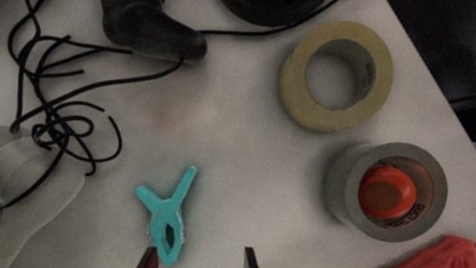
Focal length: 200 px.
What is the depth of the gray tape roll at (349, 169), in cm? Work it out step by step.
Physical size ≈ 10.1 cm
Opposite edges: (384, 143), (384, 241)
Apparent size = 241 − 143 = 98 px
Distance from the camera = focal length × physical size ÷ apparent size = 200 × 10.1 ÷ 98 = 20.6 cm
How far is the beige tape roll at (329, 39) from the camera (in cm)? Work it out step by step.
Physical size ≈ 11.4 cm
Opposite edges: (295, 47), (380, 108)
Apparent size = √((380 − 295)² + (108 − 47)²) = 105 px
Distance from the camera = focal length × physical size ÷ apparent size = 200 × 11.4 ÷ 105 = 21.7 cm
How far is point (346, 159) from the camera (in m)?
0.227
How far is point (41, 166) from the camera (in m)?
0.198
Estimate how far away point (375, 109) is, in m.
0.222
